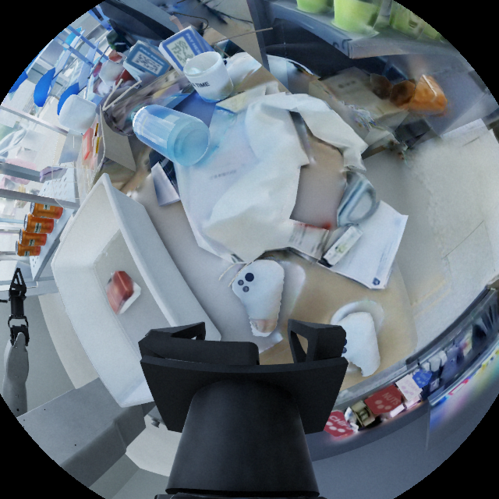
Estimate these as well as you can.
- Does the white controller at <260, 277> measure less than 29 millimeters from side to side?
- nope
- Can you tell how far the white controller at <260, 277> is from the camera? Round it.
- approx. 29 centimeters
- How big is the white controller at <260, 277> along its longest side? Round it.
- approx. 10 centimeters
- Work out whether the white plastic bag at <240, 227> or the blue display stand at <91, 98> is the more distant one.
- the blue display stand
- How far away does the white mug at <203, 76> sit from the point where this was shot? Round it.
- approx. 25 centimeters
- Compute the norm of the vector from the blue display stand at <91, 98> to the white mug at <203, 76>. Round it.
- approx. 63 centimeters
